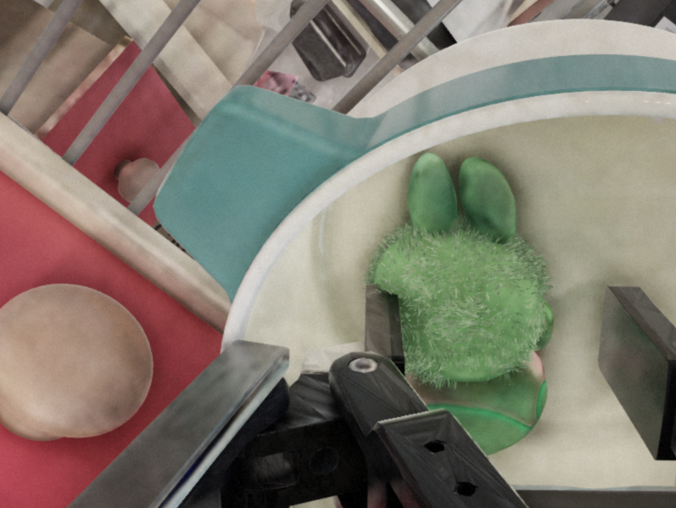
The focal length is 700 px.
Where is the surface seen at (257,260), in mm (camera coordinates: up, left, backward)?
(-1, 13, -112)

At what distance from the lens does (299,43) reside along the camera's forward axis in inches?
21.09

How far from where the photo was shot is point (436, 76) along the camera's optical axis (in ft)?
0.404

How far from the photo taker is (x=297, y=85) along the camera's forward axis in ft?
1.904

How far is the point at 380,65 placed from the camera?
15.3 cm

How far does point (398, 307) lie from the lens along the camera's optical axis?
0.486 ft

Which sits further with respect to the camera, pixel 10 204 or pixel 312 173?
pixel 10 204

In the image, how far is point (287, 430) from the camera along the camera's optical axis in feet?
0.371

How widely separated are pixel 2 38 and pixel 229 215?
33.5cm

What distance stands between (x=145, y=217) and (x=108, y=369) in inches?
12.87

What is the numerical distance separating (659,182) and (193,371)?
120 millimetres

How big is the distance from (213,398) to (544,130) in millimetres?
92

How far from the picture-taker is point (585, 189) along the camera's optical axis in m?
0.156

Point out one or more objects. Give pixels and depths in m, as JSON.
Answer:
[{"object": "green toy", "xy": [449, 338], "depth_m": 0.152}]

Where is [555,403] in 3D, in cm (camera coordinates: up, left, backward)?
(-4.1, -6.0, -19.1)

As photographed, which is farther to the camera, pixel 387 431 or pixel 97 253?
pixel 97 253

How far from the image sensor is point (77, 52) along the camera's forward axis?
37.1 cm

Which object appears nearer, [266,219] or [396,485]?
[396,485]
